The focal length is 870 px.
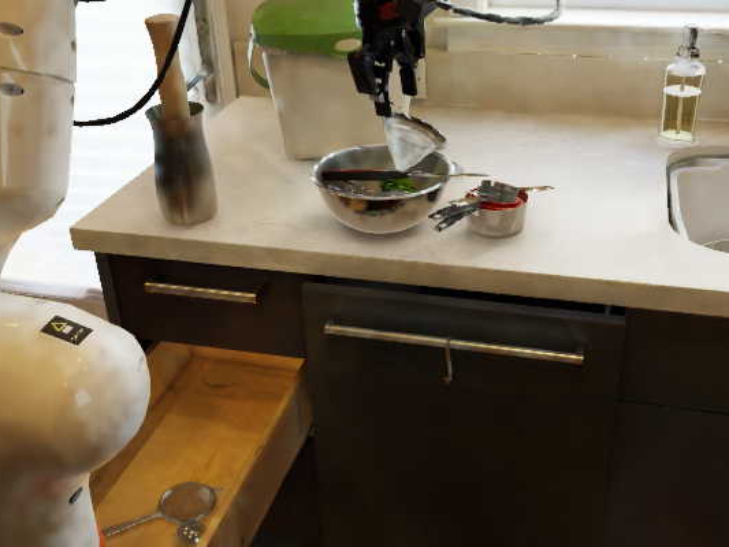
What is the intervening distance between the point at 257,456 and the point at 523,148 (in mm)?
686

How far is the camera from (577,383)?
1108mm

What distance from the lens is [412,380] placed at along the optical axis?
3.871 feet

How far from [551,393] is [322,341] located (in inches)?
12.37

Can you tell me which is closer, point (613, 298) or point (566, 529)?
point (613, 298)

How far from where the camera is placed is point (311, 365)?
1216mm

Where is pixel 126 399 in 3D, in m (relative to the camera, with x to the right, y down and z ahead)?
(-0.144, 0.077, 0.533)

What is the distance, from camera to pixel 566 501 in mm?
1207

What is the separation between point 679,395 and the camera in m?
1.133

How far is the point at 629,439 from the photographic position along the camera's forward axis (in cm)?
118.7

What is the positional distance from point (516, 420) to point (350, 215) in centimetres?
35.3

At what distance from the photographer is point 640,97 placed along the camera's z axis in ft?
5.119

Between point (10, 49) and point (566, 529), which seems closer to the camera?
point (10, 49)

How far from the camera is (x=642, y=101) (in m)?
1.563

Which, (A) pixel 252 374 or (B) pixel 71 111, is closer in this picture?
(B) pixel 71 111

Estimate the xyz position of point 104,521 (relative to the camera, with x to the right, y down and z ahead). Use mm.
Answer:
(-347, 332, 1173)

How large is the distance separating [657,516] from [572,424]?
0.749 feet
